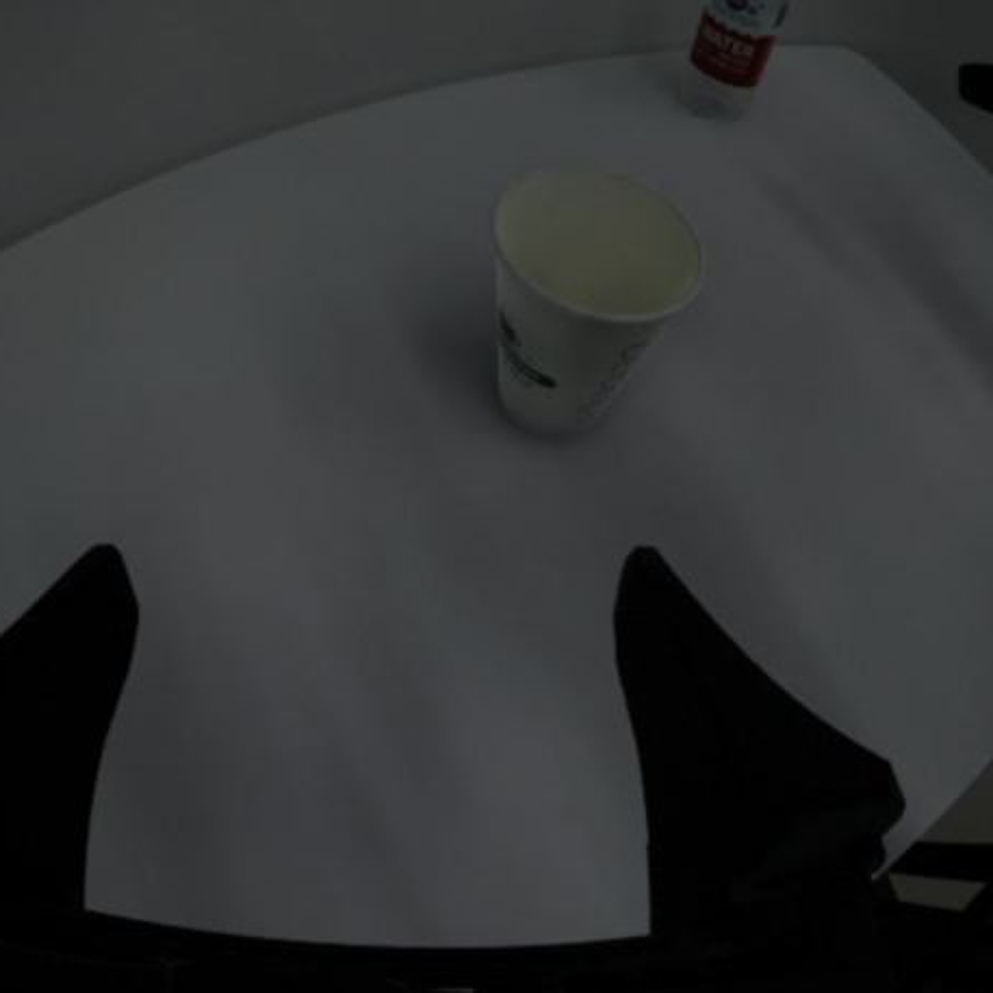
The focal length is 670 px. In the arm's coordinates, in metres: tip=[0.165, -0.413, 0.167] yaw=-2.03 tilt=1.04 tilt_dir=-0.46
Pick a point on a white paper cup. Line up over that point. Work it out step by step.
White paper cup: at (564, 280)
Spot straight below the gripper: (393, 683)
Error right in the image ≈ 0.083 m
Error up in the image ≈ 0.184 m
Image right, in the arm's axes = (cos(yaw), sin(yaw)) = (cos(-2.03), sin(-2.03)) = (-0.443, -0.896)
Image up, in the arm's axes = (-sin(yaw), cos(yaw)) = (0.896, -0.443)
Move = error right · image right + error up · image up = 0.083 · (-0.443, -0.896) + 0.184 · (0.896, -0.443) = (0.128, -0.156) m
Target = tip + move = (0.165, -0.413) + (0.128, -0.156) = (0.293, -0.569) m
Length of the move = √(0.128² + (-0.156)²) = 0.202 m
Lined up to begin with (within 0.02 m)? 0.202 ≥ 0.02, so no
